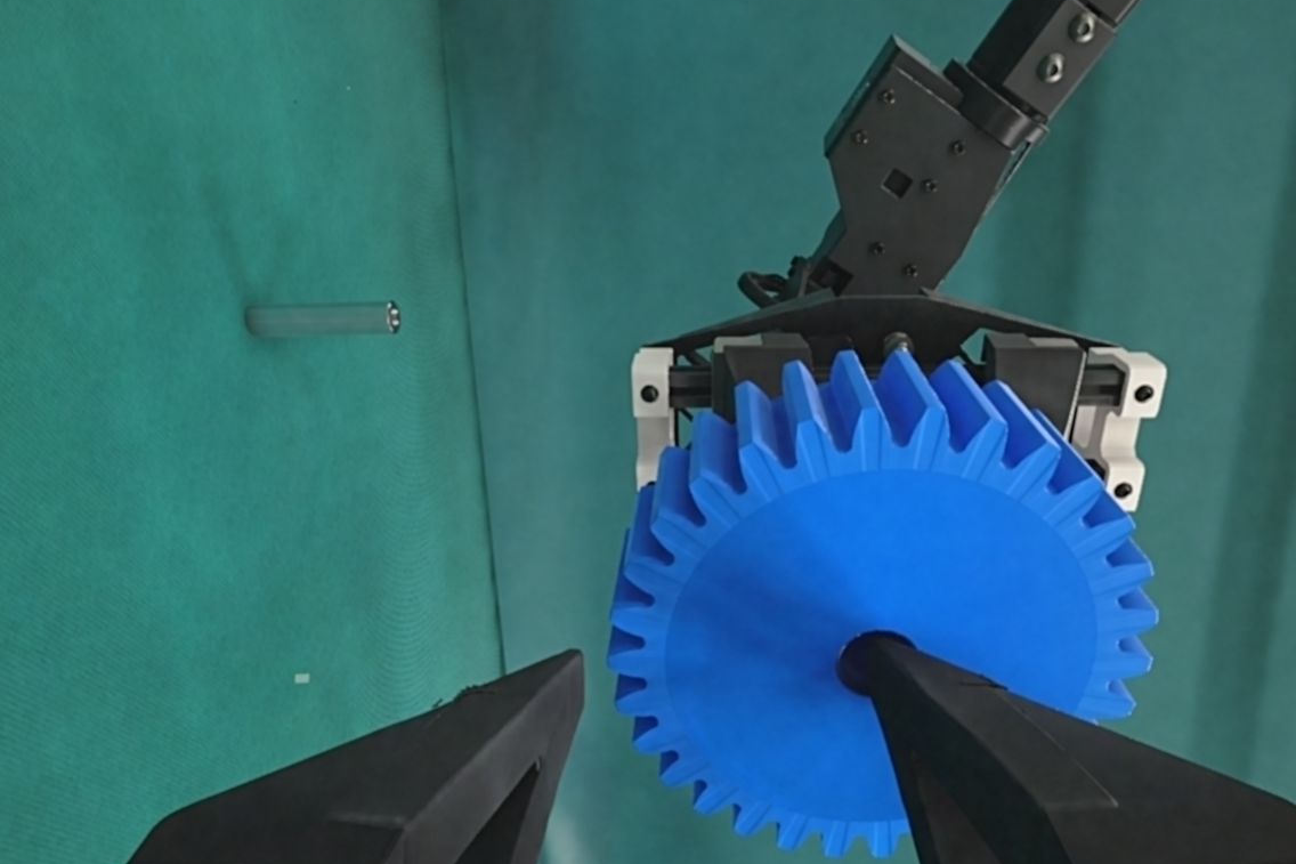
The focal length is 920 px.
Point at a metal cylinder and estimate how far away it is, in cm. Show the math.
Location: (272, 324)
Opposite edges: (244, 320), (400, 317)
Apparent size = √((400 − 244)² + (320 − 317)²) = 156 px
Real size ≈ 5.5 cm
Distance = focal length × real size ÷ apparent size = 920 × 5.5 ÷ 156 = 32.4 cm
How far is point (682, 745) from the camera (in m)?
0.174
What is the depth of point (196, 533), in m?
0.302
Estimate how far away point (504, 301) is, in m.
0.608
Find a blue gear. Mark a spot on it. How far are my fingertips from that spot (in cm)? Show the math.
Where the fingertips would meet: pixel (727, 672), depth ≈ 16.2 cm
Blue gear: pixel (738, 626), depth ≈ 16.2 cm
Ahead = object depth − fingertip depth = 16.2 − 16.2 = 0.0 cm
Right of the fingertips ≈ 0.2 cm
Down from the fingertips ≈ -0.8 cm
Total distance = √(ahead² + right² + down²) = √(0.0² + 0.2² + (-0.8)²) = 0.8 cm
